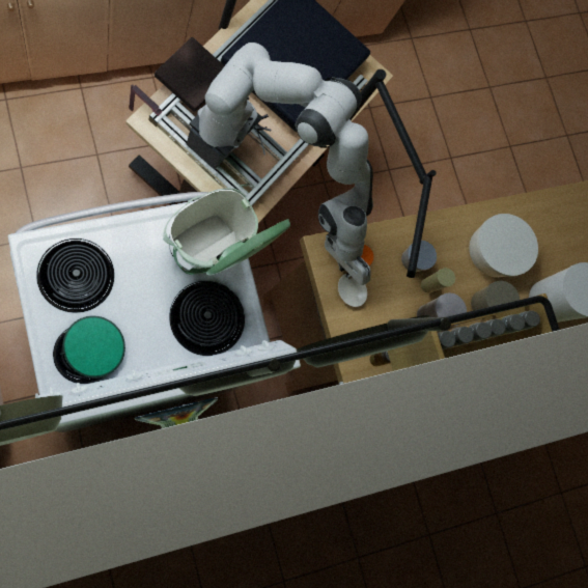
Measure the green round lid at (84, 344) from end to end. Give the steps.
True span ≈ 19.4 cm
Opposite edges: (63, 339), (124, 354)
Span in the image = √((124 − 63)² + (354 − 339)²) = 63 px
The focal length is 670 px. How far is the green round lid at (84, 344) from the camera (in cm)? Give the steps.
Distance from the camera = focal length × true span / span in the image = 670 × 19.4 / 63 = 206.3 cm
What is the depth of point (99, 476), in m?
0.851
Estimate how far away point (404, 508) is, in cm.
311.0
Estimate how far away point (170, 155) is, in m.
2.483
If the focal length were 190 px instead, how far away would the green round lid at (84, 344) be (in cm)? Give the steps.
Distance from the camera = focal length × true span / span in the image = 190 × 19.4 / 63 = 58.5 cm
